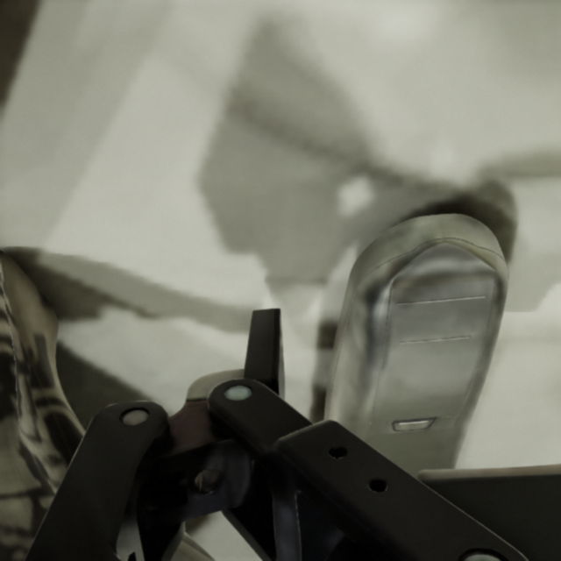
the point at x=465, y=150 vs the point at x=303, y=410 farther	point at x=303, y=410
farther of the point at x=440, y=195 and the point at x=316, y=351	point at x=316, y=351
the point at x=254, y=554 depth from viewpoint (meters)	0.324
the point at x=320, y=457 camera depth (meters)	0.092
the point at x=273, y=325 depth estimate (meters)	0.150
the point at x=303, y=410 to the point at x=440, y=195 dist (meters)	0.100
